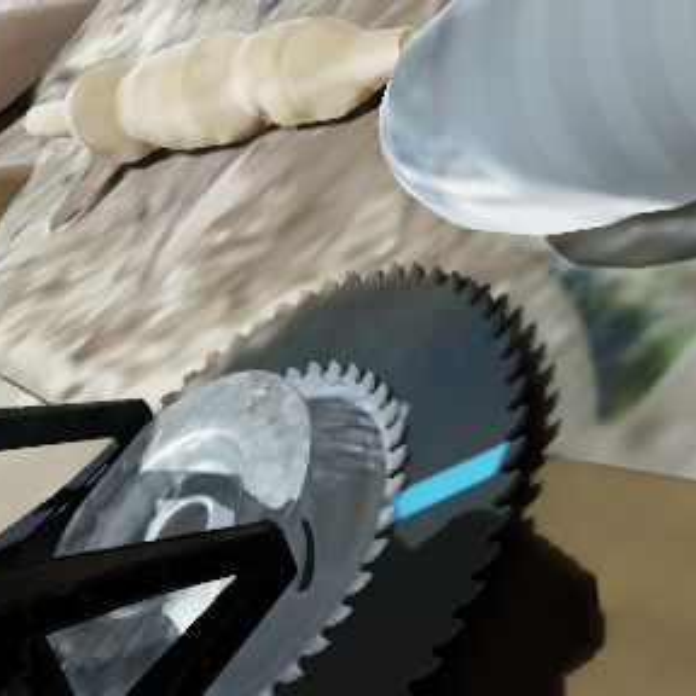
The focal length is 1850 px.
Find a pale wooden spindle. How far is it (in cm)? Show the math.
Pixel: (180, 97)
Endpoints: (212, 34), (237, 139)
Apparent span = sqrt((237 - 212)^2 + (139 - 34)^2) = 108 px
True span ≈ 3.6 cm
Depth = focal length * true span / apparent span = 1850 * 3.6 / 108 = 61.7 cm
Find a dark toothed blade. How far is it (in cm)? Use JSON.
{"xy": [445, 370], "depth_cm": 45.0}
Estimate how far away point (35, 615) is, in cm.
38.5
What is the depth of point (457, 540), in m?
0.41
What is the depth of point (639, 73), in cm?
37.9
